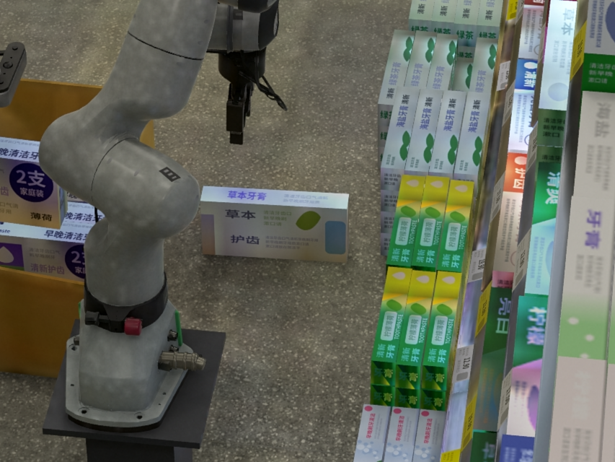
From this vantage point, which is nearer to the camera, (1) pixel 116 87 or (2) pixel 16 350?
(1) pixel 116 87

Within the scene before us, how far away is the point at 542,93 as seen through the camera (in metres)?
2.953

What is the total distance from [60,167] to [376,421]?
0.719m

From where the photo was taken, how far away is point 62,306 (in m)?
4.102

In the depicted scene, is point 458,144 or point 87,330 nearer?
point 87,330

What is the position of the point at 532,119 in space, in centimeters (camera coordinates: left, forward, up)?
(-27.6, 322.6, 13.7)

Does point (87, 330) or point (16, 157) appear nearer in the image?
point (87, 330)

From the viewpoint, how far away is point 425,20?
15.569 ft

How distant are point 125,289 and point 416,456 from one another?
56.9 cm

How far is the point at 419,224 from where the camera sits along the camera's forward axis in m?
4.247

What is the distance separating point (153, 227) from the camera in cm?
354.8

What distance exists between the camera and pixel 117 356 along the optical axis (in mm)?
3711

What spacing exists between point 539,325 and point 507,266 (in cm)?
37.9

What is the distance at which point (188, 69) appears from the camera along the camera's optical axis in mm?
3551

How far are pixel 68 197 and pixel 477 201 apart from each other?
68.2 centimetres

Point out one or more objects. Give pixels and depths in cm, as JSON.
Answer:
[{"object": "box", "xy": [310, 215], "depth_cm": 440.9}]

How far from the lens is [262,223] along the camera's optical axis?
14.535ft

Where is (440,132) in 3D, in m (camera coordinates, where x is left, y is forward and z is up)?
(-0.224, 4.426, 0.165)
